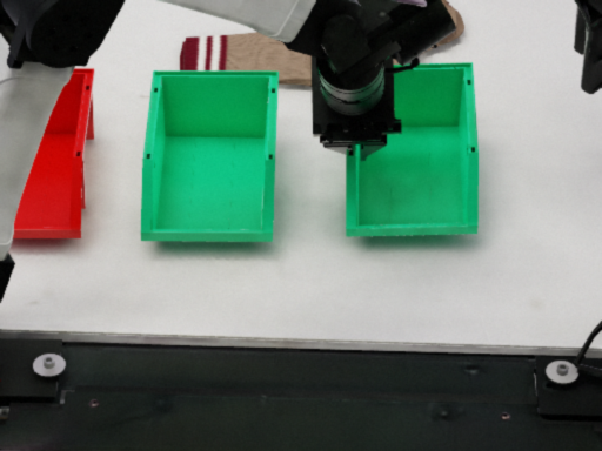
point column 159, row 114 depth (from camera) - 2.10 meters.
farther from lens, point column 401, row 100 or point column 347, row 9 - Point column 401, row 100.
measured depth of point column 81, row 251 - 2.04 meters.
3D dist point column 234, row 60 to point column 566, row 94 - 0.34 meters.
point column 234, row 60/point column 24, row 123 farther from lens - Point column 234, row 60.
